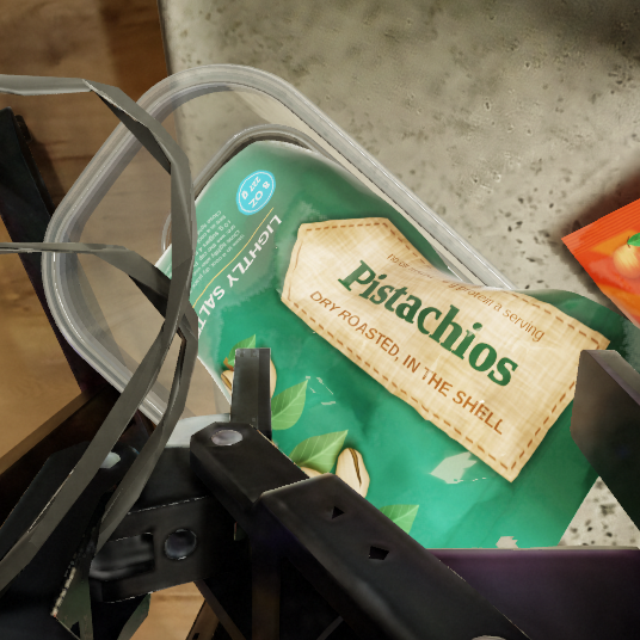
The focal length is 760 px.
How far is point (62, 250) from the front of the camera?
9.6cm

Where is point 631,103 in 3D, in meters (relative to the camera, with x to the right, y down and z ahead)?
(0.129, -0.090, 0.318)

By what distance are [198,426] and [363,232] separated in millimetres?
169

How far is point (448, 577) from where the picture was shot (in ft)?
0.273

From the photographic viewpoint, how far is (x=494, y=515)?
0.242m

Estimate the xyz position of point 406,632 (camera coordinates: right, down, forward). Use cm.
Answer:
(0.8, 3.0, 7.5)

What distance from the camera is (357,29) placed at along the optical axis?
326mm

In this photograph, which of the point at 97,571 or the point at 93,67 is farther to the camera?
the point at 93,67

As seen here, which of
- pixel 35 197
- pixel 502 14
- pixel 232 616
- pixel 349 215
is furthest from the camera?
pixel 35 197

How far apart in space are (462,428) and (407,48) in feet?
0.555

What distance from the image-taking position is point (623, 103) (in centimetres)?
31.8

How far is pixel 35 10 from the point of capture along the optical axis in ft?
3.956

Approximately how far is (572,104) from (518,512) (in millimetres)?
177

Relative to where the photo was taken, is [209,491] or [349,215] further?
[349,215]

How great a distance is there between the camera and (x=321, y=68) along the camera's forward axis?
1.088 feet

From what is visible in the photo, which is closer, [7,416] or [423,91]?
[423,91]

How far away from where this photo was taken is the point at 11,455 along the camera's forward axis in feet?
3.113

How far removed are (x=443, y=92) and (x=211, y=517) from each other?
25.6 cm

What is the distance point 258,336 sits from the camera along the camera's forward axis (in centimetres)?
28.6

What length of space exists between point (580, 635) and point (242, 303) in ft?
0.712

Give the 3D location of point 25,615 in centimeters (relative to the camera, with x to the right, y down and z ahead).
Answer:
(-3.2, 3.2, 8.2)

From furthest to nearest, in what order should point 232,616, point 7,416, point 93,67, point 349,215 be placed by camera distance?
point 7,416, point 93,67, point 349,215, point 232,616

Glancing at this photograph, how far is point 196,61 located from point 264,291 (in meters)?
0.123
